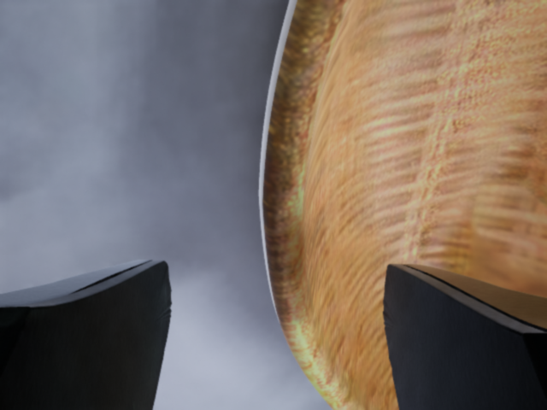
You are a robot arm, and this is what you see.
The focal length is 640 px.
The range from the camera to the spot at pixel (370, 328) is 17.5 cm.
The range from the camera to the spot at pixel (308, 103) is 9.4 cm.
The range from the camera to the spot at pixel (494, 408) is 6.3 cm.
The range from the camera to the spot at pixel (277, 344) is 20.8 cm.
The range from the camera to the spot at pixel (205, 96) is 13.3 cm.
